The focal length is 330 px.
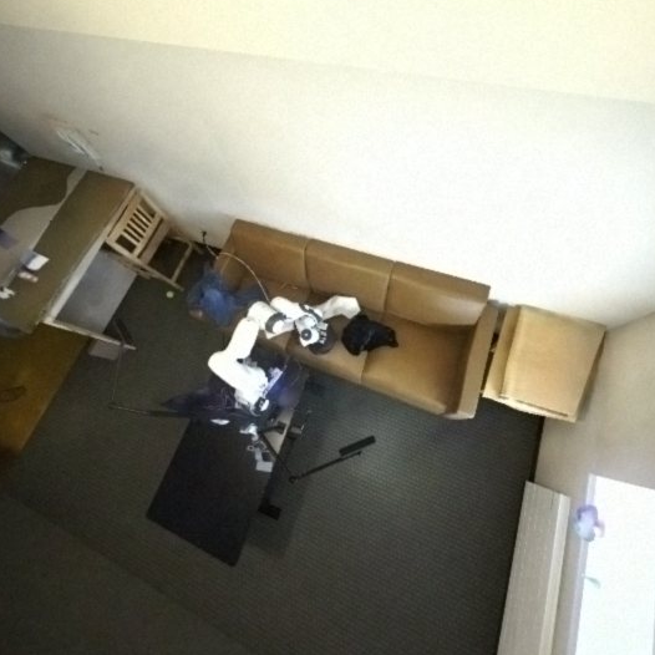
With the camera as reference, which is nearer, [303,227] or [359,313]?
[303,227]

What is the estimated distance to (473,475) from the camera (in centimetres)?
237.7

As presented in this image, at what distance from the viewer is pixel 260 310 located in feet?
5.194

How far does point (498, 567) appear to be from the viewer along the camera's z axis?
7.310ft

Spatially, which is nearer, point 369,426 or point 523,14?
point 523,14

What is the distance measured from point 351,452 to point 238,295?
1.499 metres

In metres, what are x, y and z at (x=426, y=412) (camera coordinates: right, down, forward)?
(0.748, 0.629, 2.526)

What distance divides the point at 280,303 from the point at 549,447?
6.442 ft

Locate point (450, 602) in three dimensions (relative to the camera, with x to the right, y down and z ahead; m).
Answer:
(0.776, 1.720, 2.221)

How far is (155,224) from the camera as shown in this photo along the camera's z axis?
2.560m

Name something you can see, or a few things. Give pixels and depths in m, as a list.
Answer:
- blue denim garment (219, 303): 2.342 m
- bar chair (143, 244): 2.524 m
- white cloth (333, 308): 2.331 m
- black cloth (370, 330): 2.196 m

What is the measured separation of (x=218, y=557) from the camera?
1.829 metres

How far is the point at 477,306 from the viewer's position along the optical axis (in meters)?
1.893

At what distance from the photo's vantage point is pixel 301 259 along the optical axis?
2.174 metres

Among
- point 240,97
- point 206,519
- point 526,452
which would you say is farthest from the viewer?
point 526,452

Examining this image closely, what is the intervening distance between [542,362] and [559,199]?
103.6 cm

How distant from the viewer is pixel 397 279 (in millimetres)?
1981

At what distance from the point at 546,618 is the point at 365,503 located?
3.558ft
